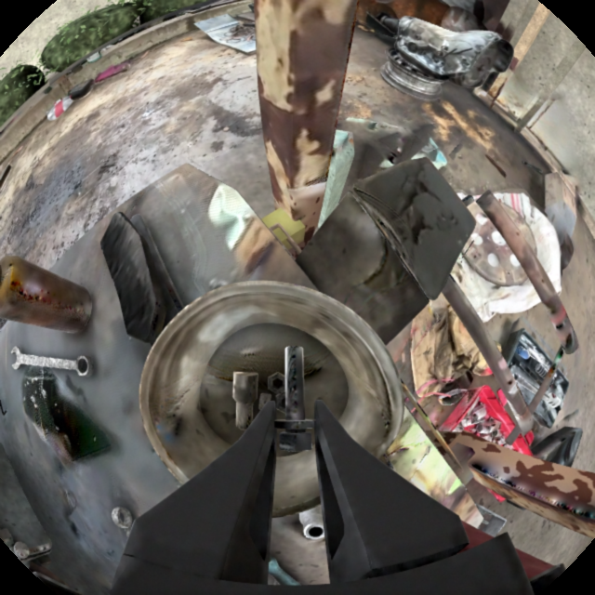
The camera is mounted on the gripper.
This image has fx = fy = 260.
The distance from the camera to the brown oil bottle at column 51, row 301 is 14.4 centimeters.
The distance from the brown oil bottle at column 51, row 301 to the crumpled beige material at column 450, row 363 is 82.3 centimeters.
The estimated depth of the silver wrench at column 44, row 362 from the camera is 17.6 centimeters.
